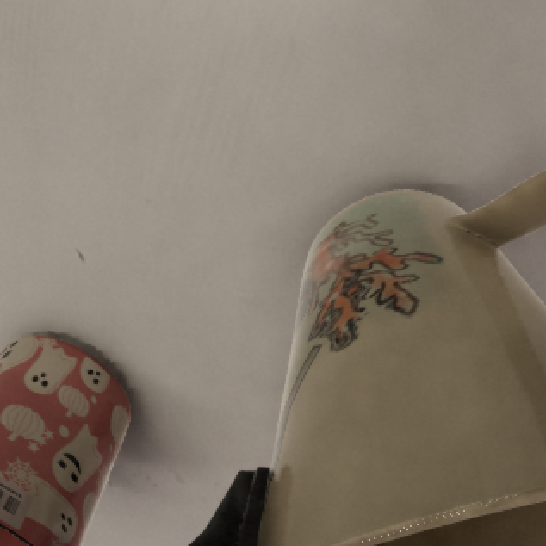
<question>So how far away from us is the cream patterned mug at (374, 453) in this picture, in cm?</question>
<answer>8.0 centimetres</answer>
<question>depth from camera for the pink mug at (54, 459)
Use cm.</question>
<answer>21.0 centimetres</answer>
<question>Report the depth value at the surface at (409, 221). Use cm.</question>
<answer>15.3 centimetres</answer>
<question>Could you estimate how far the surface at (69, 459) is from the camera, in cm?</question>
<answer>21.7 centimetres</answer>
<question>When you look at this photo, can you tell me which of the two, the surface at (173, 507) or the surface at (402, 255), is positioned farther away from the camera that took it?</question>
<answer>the surface at (173, 507)</answer>
<question>Determine whether the surface at (140, 4) is positioned at a distance of less than 30 centimetres from the camera. Reply YES or NO.</question>
<answer>YES</answer>
<question>farther from camera: the surface at (336, 99) than the surface at (415, 305)? Reply YES or NO.</question>
<answer>YES</answer>
<question>Measure the pink mug at (54, 459) to the surface at (173, 507), straight line. Use cm.</question>
<answer>17.6 centimetres</answer>
